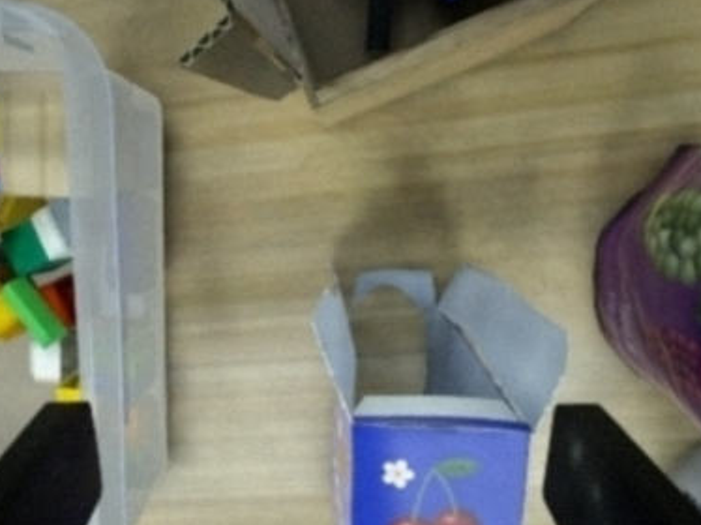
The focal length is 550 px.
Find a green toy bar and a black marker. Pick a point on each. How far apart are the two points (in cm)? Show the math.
Green toy bar: pixel (44, 314), depth ≈ 36.4 cm
Black marker: pixel (379, 17), depth ≈ 32.6 cm
Offset in the image plane ≈ 28.0 cm
Depth offset = 36.4 - 32.6 = 3.8 cm
Total distance = sqrt(offset in the image plane^2 + depth offset^2) = sqrt(28.0^2 + 3.8^2) = 28.3 cm
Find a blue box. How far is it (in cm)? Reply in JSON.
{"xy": [452, 484], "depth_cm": 21.7}
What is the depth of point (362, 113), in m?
0.358
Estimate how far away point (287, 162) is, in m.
0.370
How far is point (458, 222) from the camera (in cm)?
36.6
